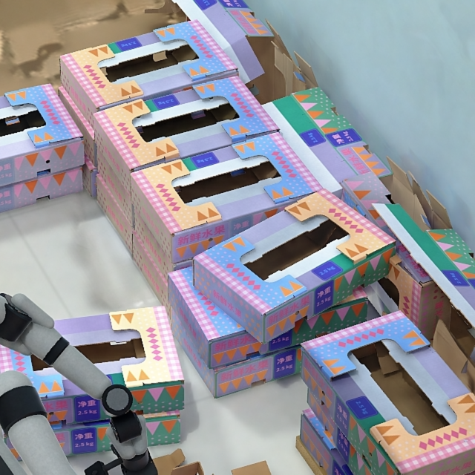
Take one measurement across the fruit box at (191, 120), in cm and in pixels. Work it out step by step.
Physical span ≈ 41.0 cm
Opposite edges: (104, 157), (253, 95)
Apparent span = √((253 − 104)² + (157 − 95)²) = 161 px
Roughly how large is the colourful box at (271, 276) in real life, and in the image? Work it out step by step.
Physical span ≈ 41.4 cm
Opposite edges: (217, 307), (370, 221)
Apparent span = √((370 − 217)² + (307 − 221)²) = 176 px
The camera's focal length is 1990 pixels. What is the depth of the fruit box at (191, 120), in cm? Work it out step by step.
Distance from the camera = focal length × physical span ÷ apparent span = 1990 × 41.0 ÷ 161 = 506.8 cm
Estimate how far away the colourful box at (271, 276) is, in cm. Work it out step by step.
Distance from the camera = focal length × physical span ÷ apparent span = 1990 × 41.4 ÷ 176 = 468.1 cm
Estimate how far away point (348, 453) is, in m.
4.210
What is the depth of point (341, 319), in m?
4.569
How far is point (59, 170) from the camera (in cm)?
508.6
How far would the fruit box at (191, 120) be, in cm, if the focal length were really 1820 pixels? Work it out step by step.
Distance from the camera = focal length × physical span ÷ apparent span = 1820 × 41.0 ÷ 161 = 463.5 cm
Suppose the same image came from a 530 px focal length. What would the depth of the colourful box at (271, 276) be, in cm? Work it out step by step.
Distance from the camera = focal length × physical span ÷ apparent span = 530 × 41.4 ÷ 176 = 124.7 cm
